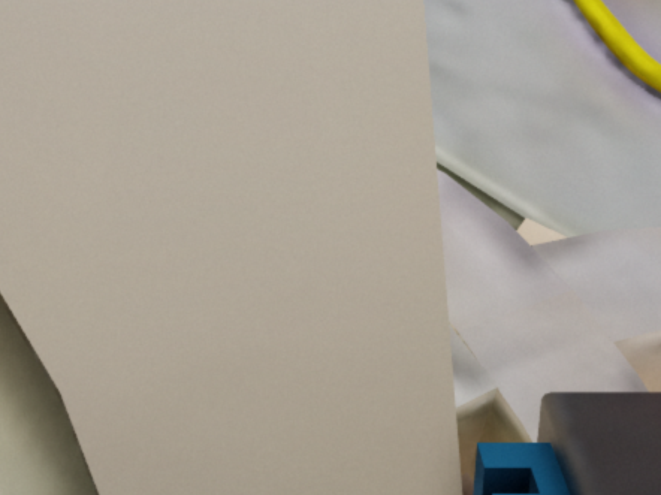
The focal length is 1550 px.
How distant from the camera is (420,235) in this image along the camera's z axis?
0.09m

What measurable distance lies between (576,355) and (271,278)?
9.0cm

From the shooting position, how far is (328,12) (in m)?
0.10

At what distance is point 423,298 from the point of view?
0.280ft

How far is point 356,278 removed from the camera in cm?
8.6

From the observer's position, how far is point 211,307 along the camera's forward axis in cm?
8.4

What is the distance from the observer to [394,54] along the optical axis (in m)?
0.09

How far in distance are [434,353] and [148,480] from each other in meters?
0.02

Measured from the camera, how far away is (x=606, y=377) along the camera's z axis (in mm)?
168

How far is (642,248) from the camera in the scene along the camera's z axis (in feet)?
0.61

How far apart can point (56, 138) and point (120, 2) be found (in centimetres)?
1.1

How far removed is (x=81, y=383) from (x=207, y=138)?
0.02 metres

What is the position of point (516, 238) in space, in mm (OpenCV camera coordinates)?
(21, -1, 181)

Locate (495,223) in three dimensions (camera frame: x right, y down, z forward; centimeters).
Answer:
(1.9, -0.3, 18.2)

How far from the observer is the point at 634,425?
0.225 feet

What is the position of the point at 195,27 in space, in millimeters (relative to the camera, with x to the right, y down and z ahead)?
(-8, -13, 94)

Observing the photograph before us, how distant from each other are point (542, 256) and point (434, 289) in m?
0.10
